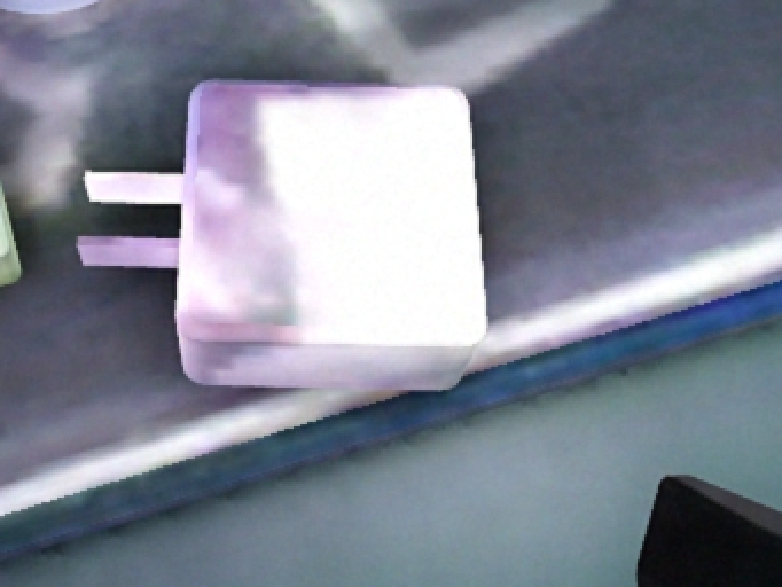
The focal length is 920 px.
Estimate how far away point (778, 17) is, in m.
0.178
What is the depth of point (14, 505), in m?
0.139
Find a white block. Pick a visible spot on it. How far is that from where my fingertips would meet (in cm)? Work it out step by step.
Where the fingertips would meet: at (317, 523), depth ≈ 9.8 cm
White block: at (292, 232), depth ≈ 13.7 cm
Forward = object depth - fingertip depth = 13.7 - 9.8 = 3.9 cm
Right of the fingertips ≈ -0.1 cm
Down from the fingertips ≈ -3.8 cm
Distance = sqrt(forward^2 + right^2 + down^2) = sqrt(3.9^2 + (-0.1)^2 + (-3.8)^2) = 5.4 cm
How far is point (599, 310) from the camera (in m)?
0.153
